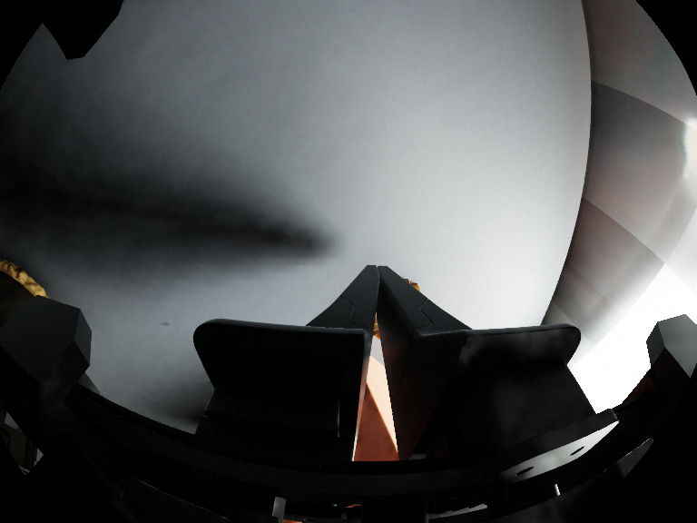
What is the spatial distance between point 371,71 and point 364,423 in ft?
0.511

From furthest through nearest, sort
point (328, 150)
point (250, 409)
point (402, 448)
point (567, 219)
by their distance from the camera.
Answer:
point (567, 219) > point (328, 150) > point (402, 448) > point (250, 409)

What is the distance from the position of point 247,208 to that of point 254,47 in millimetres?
55

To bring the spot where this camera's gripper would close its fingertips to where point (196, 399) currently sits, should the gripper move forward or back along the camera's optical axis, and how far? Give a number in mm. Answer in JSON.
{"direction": "forward", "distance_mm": 50}

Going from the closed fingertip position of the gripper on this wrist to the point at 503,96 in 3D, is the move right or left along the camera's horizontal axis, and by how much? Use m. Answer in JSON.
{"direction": "right", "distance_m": 0.060}

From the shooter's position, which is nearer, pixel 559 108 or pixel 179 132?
pixel 179 132

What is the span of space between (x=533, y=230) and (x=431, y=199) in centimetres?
11.5

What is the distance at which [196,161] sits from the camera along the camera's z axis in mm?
73

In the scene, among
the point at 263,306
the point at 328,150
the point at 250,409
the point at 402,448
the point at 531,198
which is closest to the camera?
the point at 250,409

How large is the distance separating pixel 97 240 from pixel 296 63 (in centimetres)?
9.7

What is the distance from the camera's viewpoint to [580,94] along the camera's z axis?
0.333ft

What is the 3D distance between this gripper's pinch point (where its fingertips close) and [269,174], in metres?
0.059

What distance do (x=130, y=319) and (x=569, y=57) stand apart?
276 millimetres

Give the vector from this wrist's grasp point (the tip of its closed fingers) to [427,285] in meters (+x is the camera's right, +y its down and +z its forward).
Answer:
(0.038, 0.008, 0.049)

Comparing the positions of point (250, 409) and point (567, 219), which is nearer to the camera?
point (250, 409)

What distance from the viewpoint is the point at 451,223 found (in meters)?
0.133

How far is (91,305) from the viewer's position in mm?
85

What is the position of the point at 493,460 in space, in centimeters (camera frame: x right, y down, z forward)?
(2.0, 2.7, 2.6)

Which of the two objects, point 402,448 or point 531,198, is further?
point 531,198

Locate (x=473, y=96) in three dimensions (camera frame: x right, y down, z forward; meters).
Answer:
(0.052, -0.069, 0.089)

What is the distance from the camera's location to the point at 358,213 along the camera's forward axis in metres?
0.109

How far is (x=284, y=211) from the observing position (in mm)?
97

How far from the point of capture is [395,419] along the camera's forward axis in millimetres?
72

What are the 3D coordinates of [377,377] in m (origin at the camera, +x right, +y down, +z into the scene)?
(0.020, 0.078, 0.168)

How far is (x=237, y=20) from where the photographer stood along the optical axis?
5.0 cm

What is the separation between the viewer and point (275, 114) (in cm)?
7.4
